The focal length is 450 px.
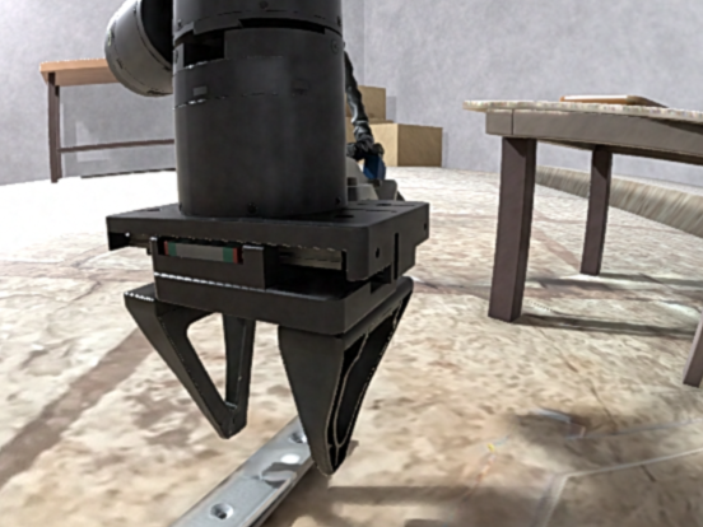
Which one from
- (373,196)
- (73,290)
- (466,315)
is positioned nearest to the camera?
(373,196)

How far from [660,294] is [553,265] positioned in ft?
0.52

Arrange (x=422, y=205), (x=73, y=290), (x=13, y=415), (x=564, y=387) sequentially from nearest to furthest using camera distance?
1. (x=422, y=205)
2. (x=13, y=415)
3. (x=564, y=387)
4. (x=73, y=290)

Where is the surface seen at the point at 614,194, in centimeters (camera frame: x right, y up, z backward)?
(91.0, 24.0, -134.8)

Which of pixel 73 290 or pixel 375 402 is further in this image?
pixel 73 290

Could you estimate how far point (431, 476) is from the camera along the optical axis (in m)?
0.19

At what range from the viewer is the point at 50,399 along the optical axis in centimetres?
22.6

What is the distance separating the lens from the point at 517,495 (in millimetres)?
174

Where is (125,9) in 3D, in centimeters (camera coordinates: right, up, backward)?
(-9.5, 11.0, -15.3)

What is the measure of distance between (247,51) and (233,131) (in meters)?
0.02

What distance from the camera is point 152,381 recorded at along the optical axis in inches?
10.34

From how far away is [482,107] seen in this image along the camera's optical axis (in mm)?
327

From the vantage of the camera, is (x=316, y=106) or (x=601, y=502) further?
(x=601, y=502)

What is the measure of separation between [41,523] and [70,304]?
30.2 cm

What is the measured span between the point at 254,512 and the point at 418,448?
0.303 feet

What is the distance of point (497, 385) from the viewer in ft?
0.90

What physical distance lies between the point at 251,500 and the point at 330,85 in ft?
0.51

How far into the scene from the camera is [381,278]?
0.401 ft

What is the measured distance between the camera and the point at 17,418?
0.20 metres

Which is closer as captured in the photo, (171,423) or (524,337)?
(171,423)

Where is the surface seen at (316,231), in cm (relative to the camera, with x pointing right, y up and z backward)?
(-0.8, 0.8, -10.5)

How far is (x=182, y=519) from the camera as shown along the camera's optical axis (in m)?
0.14

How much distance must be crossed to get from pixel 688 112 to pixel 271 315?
273 millimetres
